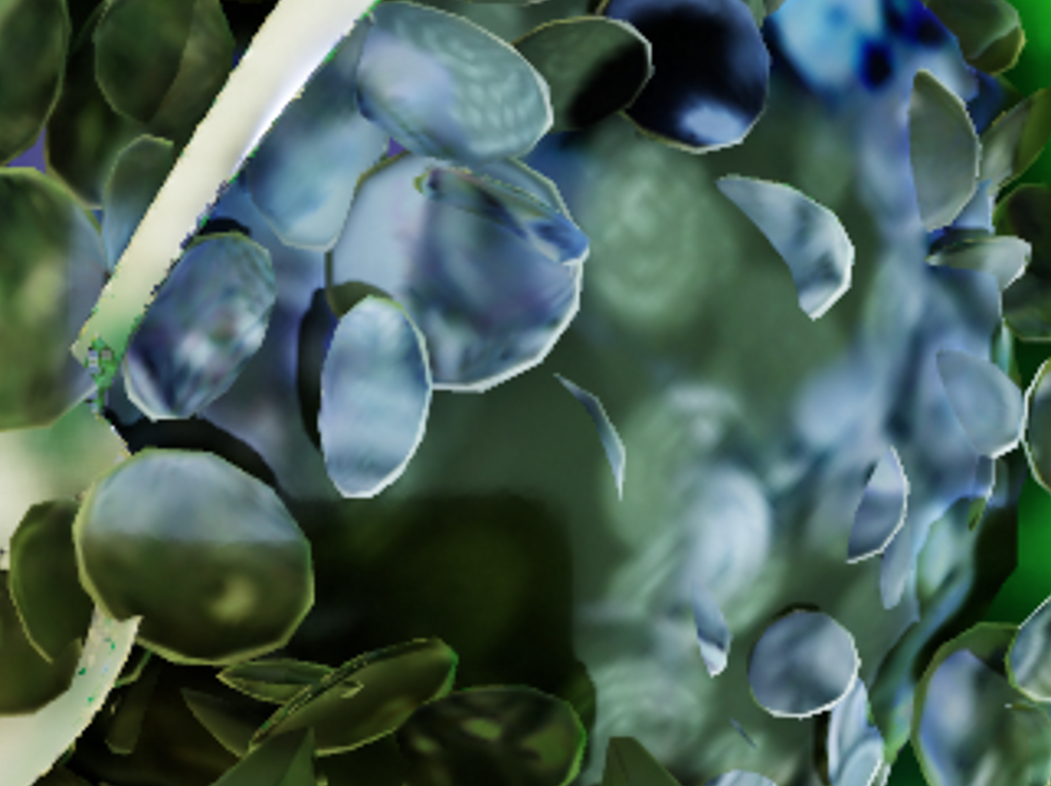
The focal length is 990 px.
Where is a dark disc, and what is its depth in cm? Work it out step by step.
Pixel: (446, 748)
Edge pixels: (409, 768), (585, 742)
Apparent size = sqrt((585 - 409)**2 + (768 - 742)**2) = 178 px
Real size ~ 2.2 cm
Distance from the camera = focal length * real size / apparent size = 990 * 2.2 / 178 = 12.2 cm
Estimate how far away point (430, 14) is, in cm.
9.4
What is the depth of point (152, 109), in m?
0.089
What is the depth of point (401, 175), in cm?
9.5
